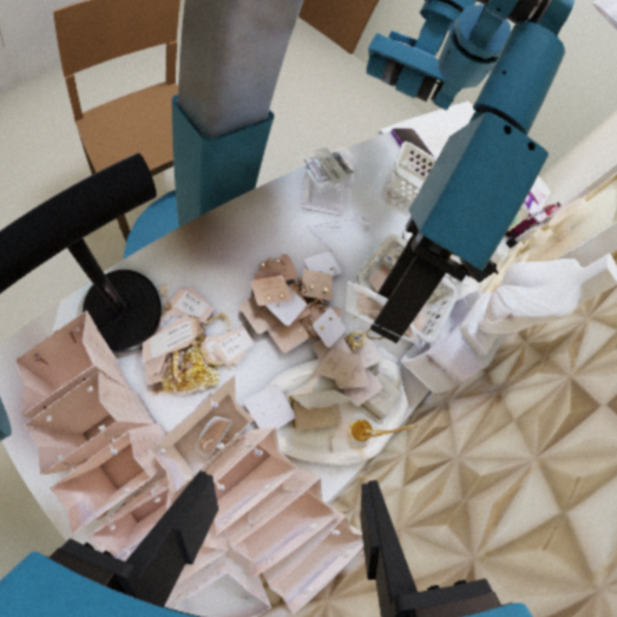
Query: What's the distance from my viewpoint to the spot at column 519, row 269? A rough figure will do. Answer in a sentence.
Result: The picture puts the spot at column 519, row 269 at a depth of 36 cm.
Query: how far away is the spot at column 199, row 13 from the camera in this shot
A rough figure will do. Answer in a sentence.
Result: The spot at column 199, row 13 has a depth from the camera of 28 cm.
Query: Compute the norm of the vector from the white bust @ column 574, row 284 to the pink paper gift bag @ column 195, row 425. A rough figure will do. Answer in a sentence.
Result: The direct distance between the white bust @ column 574, row 284 and the pink paper gift bag @ column 195, row 425 works out to 48 cm.
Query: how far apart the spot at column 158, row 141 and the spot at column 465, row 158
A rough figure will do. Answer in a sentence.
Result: Measured in 3D, the distance from the spot at column 158, row 141 to the spot at column 465, row 158 is 99 cm.
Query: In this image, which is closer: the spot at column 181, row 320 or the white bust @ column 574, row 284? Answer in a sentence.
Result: Looking at the spot at column 181, row 320 and the white bust @ column 574, row 284, what sits nearer the lens is the white bust @ column 574, row 284.
